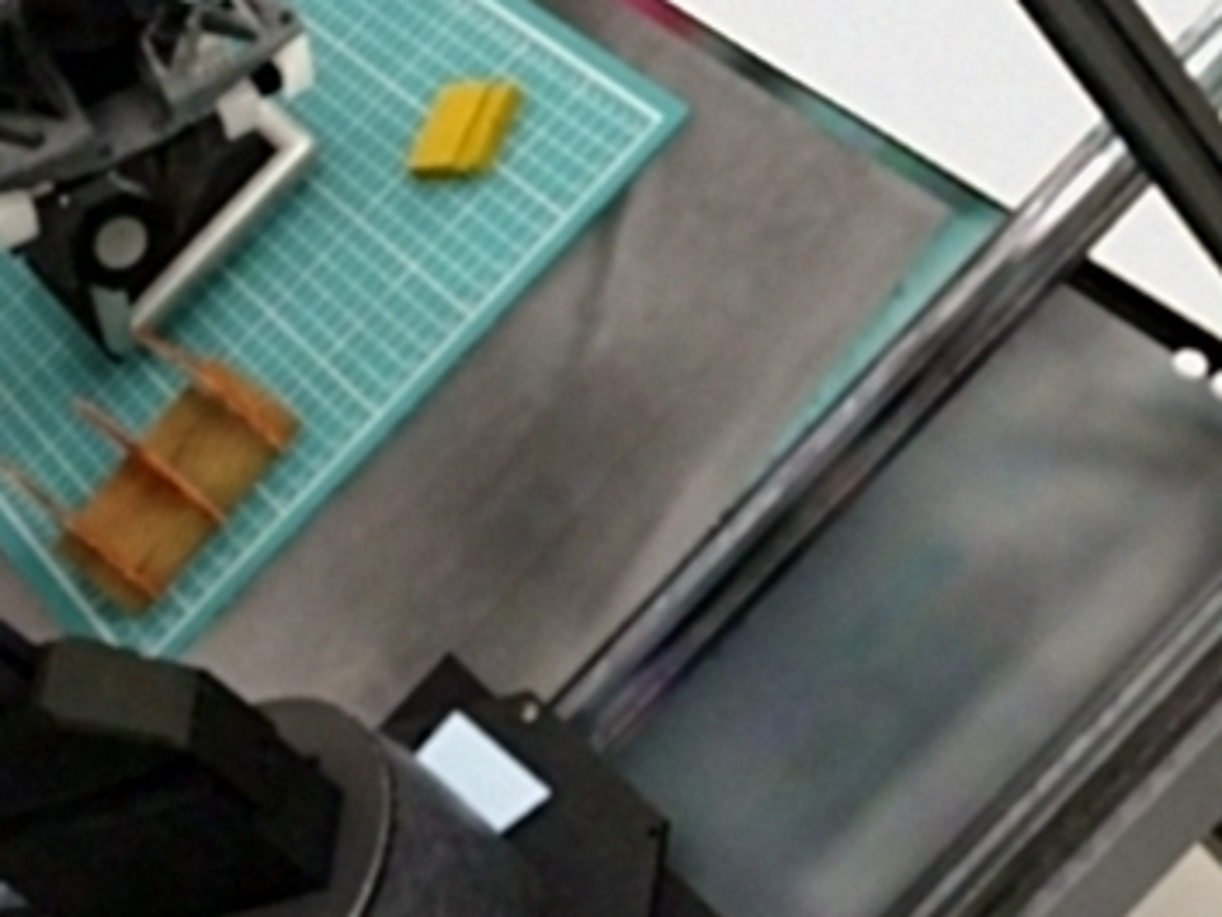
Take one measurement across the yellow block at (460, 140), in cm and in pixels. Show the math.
True size ≈ 4.2 cm
Endpoints: (441, 180), (489, 84)
Apparent size = √((489 − 441)² + (180 − 84)²) = 107 px
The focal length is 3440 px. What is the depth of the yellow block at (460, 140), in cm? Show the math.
Distance from the camera = focal length × true size ÷ apparent size = 3440 × 4.2 ÷ 107 = 135.0 cm
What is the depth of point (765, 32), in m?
2.503
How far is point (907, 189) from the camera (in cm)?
115.9
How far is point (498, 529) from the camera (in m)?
1.191
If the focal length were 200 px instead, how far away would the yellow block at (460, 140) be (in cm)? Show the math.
Distance from the camera = focal length × true size ÷ apparent size = 200 × 4.2 ÷ 107 = 7.9 cm
